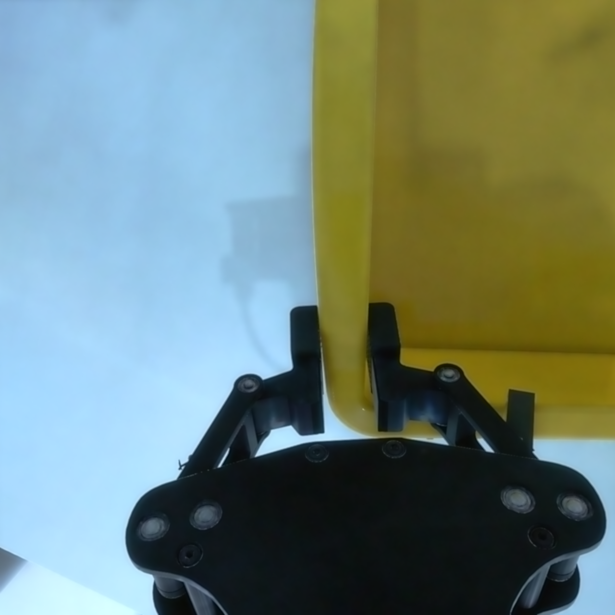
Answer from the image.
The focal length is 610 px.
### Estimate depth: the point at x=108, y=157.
23.3 cm.

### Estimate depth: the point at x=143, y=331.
24.4 cm.

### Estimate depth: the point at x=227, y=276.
24.0 cm.

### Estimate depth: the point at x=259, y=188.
23.5 cm.

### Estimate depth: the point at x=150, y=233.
23.8 cm.

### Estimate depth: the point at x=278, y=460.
12.7 cm.

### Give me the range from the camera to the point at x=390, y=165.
22.2 cm.

